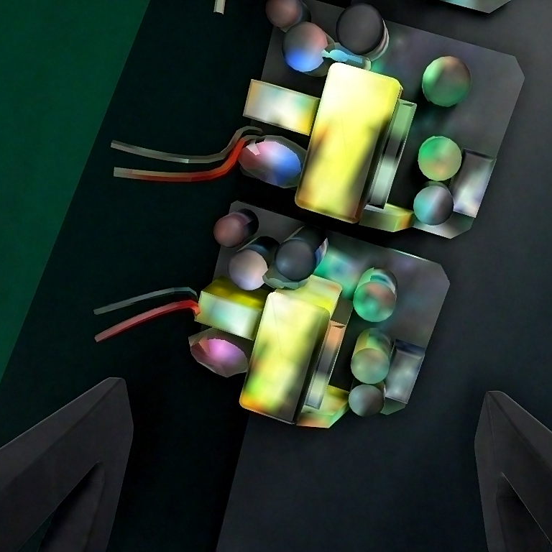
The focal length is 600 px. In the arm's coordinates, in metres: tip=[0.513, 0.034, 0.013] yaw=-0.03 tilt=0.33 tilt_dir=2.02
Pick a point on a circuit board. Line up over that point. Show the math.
Circuit board: at (329, 340)
Going straight down, the gripper lands at: (308, 401)
Gap right in the picture ≈ 0.004 m
Gap up in the picture ≈ 0.012 m
Picture right, in the arm's axes = (cos(yaw), sin(yaw)) = (cos(-0.03), sin(-0.03)) = (1.000, -0.030)
Picture up, in the arm's axes = (-sin(yaw), cos(yaw)) = (0.030, 1.000)
Move = gap right × picture right + gap up × picture up = 0.004 × (1.000, -0.030) + 0.012 × (0.030, 1.000) = (0.004, 0.012) m
Target = tip + move = (0.513, 0.034) + (0.004, 0.012) = (0.517, 0.046) m
Length of the move = √(0.004² + 0.012²) = 0.013 m
Already lined up (within 0.02 m)? 0.013 < 0.02, so yes
